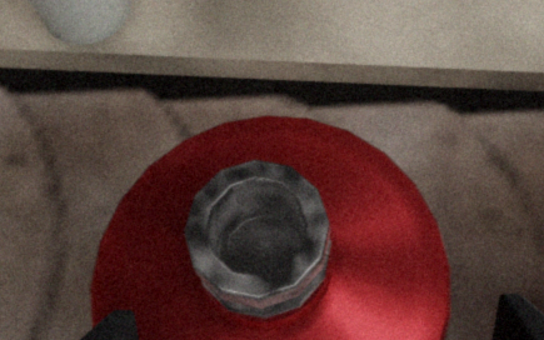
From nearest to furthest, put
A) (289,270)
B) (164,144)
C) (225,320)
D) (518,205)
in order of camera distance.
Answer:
(289,270) < (225,320) < (518,205) < (164,144)

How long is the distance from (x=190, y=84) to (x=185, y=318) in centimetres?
22.8

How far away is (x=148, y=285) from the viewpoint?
0.143 metres

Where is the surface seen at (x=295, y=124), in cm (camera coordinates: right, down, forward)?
(0.6, -1.1, 16.0)

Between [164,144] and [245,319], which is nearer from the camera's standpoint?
[245,319]

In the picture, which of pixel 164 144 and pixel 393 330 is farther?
pixel 164 144

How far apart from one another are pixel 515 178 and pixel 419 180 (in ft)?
0.156

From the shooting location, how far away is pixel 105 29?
0.335 m

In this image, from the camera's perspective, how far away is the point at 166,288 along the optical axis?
14.0 cm

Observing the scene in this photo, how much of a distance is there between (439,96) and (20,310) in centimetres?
22.3

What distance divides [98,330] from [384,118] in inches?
10.18

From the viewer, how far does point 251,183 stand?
115mm

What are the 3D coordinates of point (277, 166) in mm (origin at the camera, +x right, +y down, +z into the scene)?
(1, -1, 115)

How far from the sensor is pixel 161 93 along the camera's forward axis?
35.0cm

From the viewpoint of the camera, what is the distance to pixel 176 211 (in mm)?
147

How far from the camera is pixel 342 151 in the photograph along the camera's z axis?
6.09 inches

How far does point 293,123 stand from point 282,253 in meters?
0.041

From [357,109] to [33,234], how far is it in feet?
0.547

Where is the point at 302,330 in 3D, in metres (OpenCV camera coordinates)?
(0.006, 0.031, 0.132)

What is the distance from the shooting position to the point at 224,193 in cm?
11.4

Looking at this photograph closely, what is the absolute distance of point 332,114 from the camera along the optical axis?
1.117 ft

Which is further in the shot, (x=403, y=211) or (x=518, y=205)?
(x=518, y=205)

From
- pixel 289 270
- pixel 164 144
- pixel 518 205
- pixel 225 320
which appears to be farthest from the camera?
pixel 164 144
